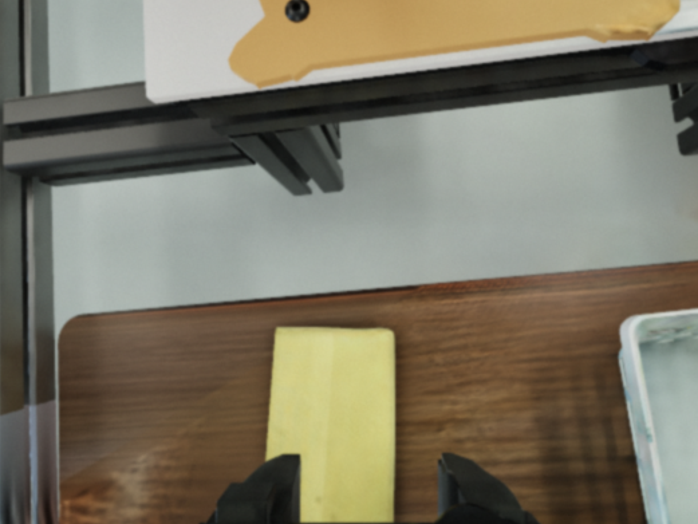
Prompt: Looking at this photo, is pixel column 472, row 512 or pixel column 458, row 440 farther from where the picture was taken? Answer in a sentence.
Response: Pixel column 458, row 440 lies farther out.

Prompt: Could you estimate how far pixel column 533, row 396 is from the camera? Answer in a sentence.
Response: Pixel column 533, row 396 sits about 9.5 in away.

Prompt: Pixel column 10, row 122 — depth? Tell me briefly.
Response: About 9.8 in.

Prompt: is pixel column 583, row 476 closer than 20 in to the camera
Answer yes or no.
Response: yes

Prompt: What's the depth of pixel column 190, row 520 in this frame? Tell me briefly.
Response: 10.2 in.

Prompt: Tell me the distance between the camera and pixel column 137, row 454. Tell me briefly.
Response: 10.5 in.

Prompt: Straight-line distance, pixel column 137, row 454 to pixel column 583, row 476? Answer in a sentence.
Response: It's about 9.2 in.

